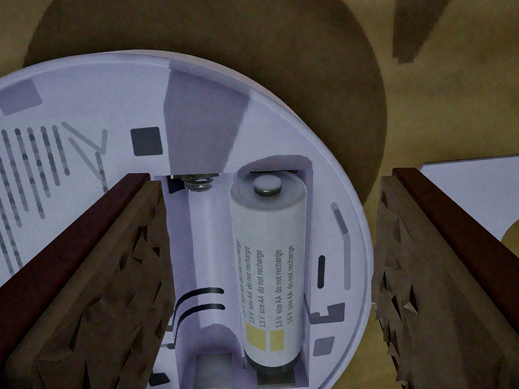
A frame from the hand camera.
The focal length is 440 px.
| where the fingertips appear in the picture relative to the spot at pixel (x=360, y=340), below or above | above |
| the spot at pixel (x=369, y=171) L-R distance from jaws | right 1 inch |
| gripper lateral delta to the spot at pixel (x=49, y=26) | left 2 inches |
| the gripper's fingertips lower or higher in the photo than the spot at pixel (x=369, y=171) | lower |
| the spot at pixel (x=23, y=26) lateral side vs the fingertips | left |
